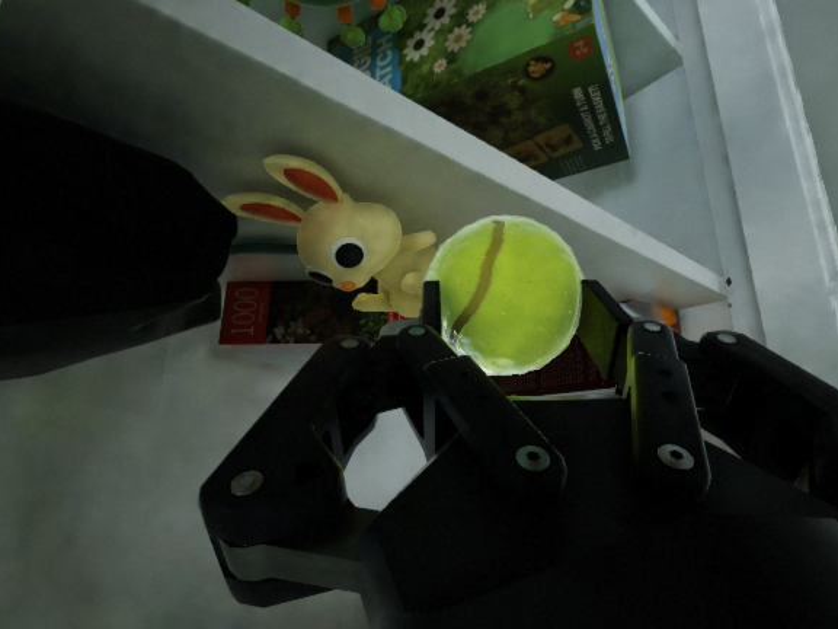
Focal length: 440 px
How do I reposition the tool tip sideways and up or down so it's aimed at the yellow rabbit toy at <380, 251> in inches? 2.2 inches left, 0.0 inches up
how far in front of the tool tip is the dark green strip at <278, 251>, along the approach
In inches, please. 5.1 inches
Sideways, where's the dark green strip at <278, 251> compared to the fingertips in inches? 5.2 inches left
Given the gripper's current pointing direction, how far ahead of the fingertips is the yellow rabbit toy at <380, 251> in inches? 2.5 inches
